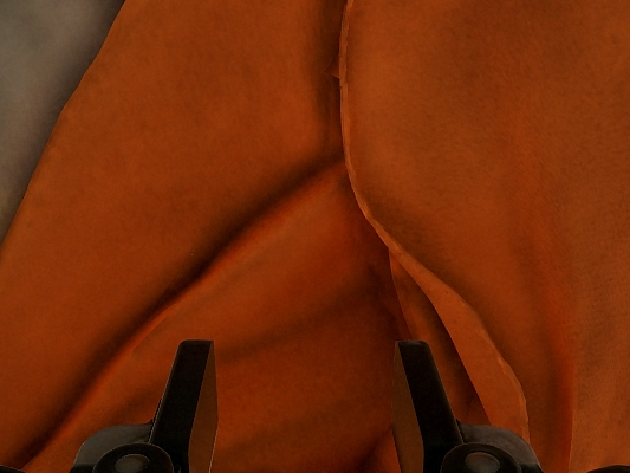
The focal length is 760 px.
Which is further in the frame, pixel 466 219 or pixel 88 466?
pixel 466 219

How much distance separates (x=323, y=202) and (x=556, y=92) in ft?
0.249

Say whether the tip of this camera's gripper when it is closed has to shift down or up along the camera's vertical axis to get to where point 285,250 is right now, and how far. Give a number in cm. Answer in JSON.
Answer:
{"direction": "up", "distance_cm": 2.5}

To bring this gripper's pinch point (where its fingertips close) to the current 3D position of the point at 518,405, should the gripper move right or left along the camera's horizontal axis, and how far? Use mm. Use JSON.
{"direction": "right", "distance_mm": 55}

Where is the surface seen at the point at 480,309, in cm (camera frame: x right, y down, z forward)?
(5.1, 2.2, 23.6)

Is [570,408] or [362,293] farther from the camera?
[362,293]

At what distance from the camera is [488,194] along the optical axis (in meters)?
0.232

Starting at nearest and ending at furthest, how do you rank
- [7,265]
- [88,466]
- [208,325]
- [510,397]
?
[88,466]
[510,397]
[7,265]
[208,325]

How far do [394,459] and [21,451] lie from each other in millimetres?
124

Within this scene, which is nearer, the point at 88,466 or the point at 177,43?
the point at 88,466

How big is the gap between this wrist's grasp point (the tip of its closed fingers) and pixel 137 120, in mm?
96

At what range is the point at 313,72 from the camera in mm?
233

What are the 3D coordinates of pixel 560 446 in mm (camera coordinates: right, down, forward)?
(72, 62, 224)

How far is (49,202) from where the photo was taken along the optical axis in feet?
0.714

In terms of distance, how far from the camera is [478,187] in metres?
0.232

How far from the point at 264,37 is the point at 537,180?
0.091 m

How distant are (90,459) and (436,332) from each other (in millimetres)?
136

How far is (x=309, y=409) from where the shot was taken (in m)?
0.250

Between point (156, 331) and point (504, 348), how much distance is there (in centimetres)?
11.1

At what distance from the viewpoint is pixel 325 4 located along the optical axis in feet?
0.738

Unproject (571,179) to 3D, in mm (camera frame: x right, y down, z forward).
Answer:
(75, -17, 222)

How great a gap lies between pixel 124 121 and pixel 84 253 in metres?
0.047

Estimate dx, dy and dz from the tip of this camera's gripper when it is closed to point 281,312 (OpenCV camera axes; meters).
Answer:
(-0.009, -0.003, 0.104)

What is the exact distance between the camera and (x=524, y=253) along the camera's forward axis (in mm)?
234

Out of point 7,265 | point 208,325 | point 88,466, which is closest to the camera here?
point 88,466

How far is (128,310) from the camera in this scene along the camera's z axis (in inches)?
10.20

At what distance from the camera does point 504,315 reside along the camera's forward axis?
0.236 metres
